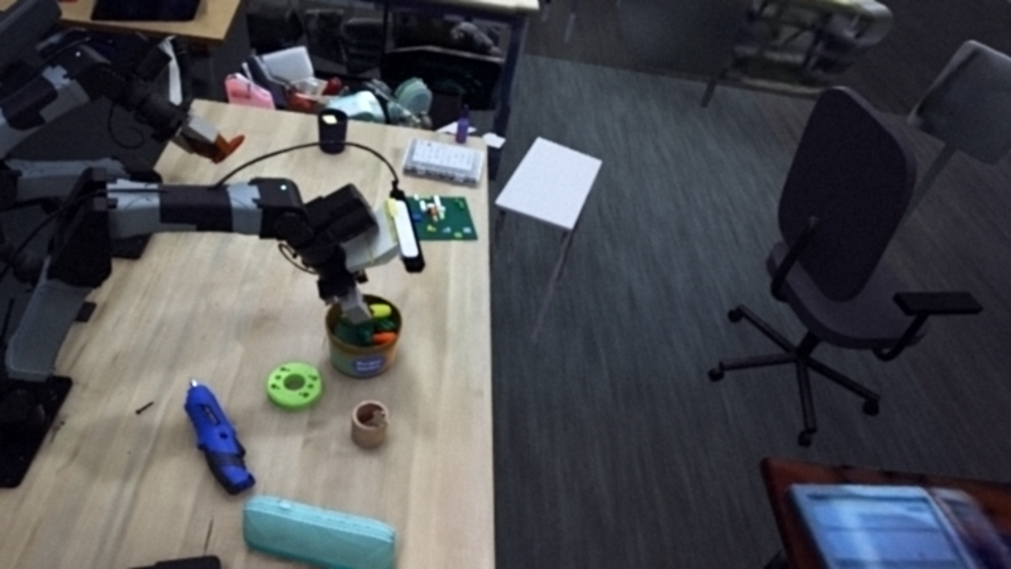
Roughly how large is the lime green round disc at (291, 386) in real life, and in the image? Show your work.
Real size ≈ 9.0 cm
Edges: (265, 386), (320, 386)
Size in pixels = 320 − 265 = 55 px
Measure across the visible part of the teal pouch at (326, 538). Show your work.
Real size ≈ 21.7 cm
Edges: (242, 519), (394, 554)
Size in pixels = √((394 − 242)² + (554 − 519)²) = 156 px
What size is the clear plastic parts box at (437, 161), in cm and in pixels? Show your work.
Real size ≈ 18.7 cm
Edges: (405, 155), (480, 170)
Size in pixels = √((480 − 405)² + (170 − 155)²) = 76 px
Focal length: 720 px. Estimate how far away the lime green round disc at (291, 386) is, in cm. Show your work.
Depth = focal length × real size / size in pixels = 720 × 9.0 / 55 = 117.8 cm
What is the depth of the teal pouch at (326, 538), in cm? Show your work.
Depth = focal length × real size / size in pixels = 720 × 21.7 / 156 = 100.2 cm
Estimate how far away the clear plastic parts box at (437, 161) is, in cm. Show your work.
Depth = focal length × real size / size in pixels = 720 × 18.7 / 76 = 177.2 cm
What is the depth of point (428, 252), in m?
1.568
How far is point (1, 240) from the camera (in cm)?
108.5
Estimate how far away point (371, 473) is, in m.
1.149
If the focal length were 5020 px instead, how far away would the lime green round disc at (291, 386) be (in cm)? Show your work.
Depth = focal length × real size / size in pixels = 5020 × 9.0 / 55 = 821.5 cm
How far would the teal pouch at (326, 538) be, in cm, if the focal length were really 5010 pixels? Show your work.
Depth = focal length × real size / size in pixels = 5010 × 21.7 / 156 = 696.9 cm
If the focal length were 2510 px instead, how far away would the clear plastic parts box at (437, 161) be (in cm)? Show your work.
Depth = focal length × real size / size in pixels = 2510 × 18.7 / 76 = 617.6 cm
